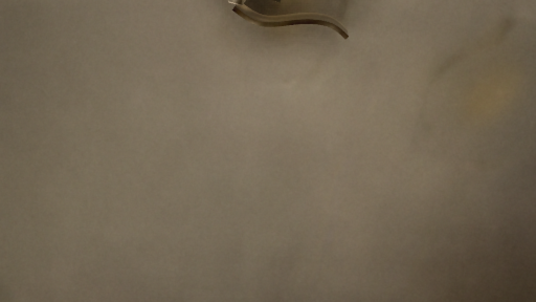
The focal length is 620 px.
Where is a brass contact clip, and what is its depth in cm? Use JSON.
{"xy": [302, 20], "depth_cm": 9.2}
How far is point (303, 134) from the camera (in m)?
0.104
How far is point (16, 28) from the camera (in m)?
0.101
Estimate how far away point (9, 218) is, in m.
0.114
